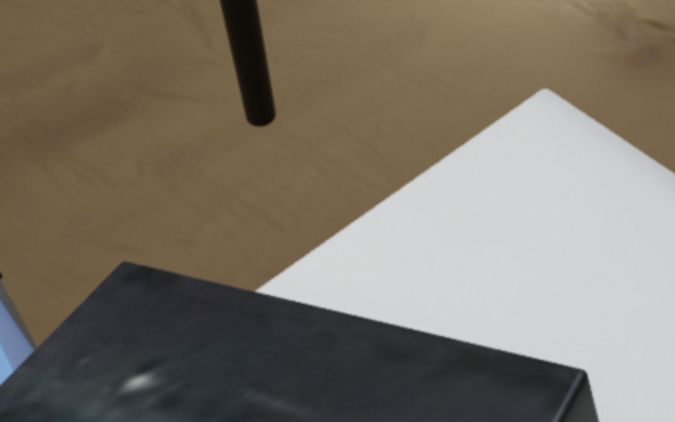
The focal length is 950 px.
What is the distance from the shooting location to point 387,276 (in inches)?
17.61

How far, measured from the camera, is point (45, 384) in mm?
336

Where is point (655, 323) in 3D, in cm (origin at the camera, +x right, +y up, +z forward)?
(13.7, -4.9, 42.1)

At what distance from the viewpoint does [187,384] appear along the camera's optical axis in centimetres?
31.3

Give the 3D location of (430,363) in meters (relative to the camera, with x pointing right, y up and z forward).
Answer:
(0.027, -0.046, 0.287)

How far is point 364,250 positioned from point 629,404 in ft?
0.446

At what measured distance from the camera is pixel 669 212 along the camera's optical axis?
0.456 metres

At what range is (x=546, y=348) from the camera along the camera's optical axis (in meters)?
0.417

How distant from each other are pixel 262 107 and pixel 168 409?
99.6 cm

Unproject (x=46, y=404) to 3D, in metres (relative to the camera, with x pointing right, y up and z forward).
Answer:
(-0.102, -0.068, 0.327)

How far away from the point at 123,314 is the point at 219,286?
0.129ft

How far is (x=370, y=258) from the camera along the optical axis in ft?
1.491

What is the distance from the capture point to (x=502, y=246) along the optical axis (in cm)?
45.2

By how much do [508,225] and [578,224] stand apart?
0.032 meters

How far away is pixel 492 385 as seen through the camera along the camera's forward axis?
272 mm

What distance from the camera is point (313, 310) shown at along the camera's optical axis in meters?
0.323

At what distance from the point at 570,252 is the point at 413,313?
79 millimetres

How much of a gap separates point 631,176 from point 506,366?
0.736 feet
